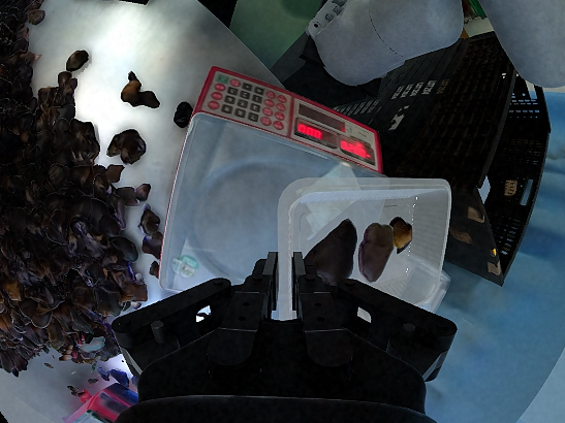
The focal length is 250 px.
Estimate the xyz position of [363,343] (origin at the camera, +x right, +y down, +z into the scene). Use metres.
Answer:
(0.026, 0.043, 0.069)

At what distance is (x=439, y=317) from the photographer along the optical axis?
7.4 centimetres

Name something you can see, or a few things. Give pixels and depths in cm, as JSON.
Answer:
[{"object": "mushroom", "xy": [85, 173], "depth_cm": 28.5}, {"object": "black plastic crate", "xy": [460, 118], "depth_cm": 36.8}]

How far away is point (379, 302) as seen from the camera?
0.090 metres

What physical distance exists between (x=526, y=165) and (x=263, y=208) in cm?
81.1

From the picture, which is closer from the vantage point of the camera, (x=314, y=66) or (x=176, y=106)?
(x=176, y=106)

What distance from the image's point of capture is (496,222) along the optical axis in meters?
0.518

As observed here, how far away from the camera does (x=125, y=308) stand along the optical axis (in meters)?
0.353

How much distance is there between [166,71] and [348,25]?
0.939 feet

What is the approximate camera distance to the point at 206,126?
25.0 centimetres

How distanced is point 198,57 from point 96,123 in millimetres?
194

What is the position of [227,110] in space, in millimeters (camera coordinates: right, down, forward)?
(-70, -128, 290)

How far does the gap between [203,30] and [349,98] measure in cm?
31.2

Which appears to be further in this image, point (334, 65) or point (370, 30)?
point (334, 65)

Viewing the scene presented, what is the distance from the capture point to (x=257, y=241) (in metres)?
0.303

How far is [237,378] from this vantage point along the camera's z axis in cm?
5.3

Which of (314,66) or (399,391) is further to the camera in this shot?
(314,66)

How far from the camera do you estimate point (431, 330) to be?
0.221 feet
